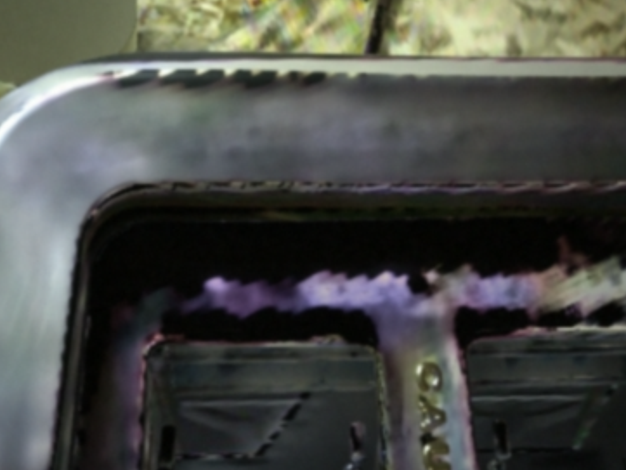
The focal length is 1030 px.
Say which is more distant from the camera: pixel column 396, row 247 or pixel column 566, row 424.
Pixel column 566, row 424.
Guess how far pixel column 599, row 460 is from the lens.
~25.2 centimetres.
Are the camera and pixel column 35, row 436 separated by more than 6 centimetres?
Yes.
